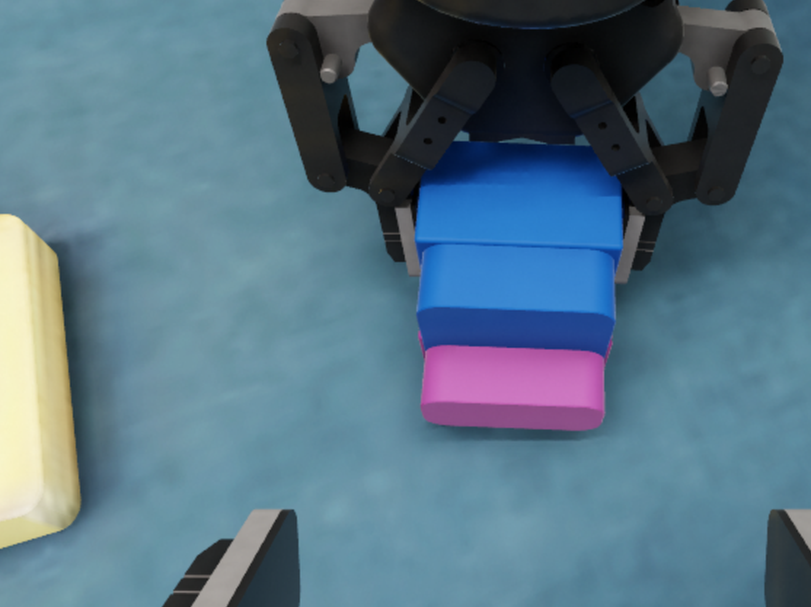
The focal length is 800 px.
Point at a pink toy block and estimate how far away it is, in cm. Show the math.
Pixel: (450, 383)
Endpoints: (422, 378), (604, 385)
Apparent span = sqrt((604 - 422)**2 + (385 - 378)**2) = 182 px
Physical span ~ 5.8 cm
Distance from the camera = focal length * physical span / apparent span = 800 * 5.8 / 182 = 25.5 cm
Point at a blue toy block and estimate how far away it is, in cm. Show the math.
Pixel: (535, 249)
Endpoints: (415, 244), (621, 252)
Apparent span = sqrt((621 - 415)**2 + (252 - 244)**2) = 206 px
Physical span ~ 6.2 cm
Distance from the camera = focal length * physical span / apparent span = 800 * 6.2 / 206 = 24.1 cm
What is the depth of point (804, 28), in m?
0.39
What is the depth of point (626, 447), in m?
0.29
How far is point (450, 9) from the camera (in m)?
0.18
